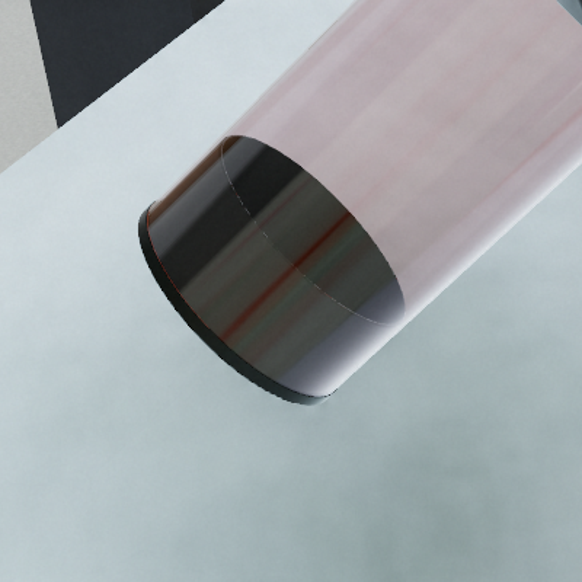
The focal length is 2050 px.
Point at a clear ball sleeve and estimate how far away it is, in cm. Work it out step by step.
Pixel: (495, 85)
Edge pixels: (287, 68), (469, 265)
Size in pixels = sqrt((469 - 287)^2 + (265 - 68)^2) = 268 px
Actual size: about 4.4 cm
Depth = focal length * actual size / size in pixels = 2050 * 4.4 / 268 = 33.7 cm
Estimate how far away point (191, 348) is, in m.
0.40
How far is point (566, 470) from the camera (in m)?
0.37
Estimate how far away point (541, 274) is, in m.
0.41
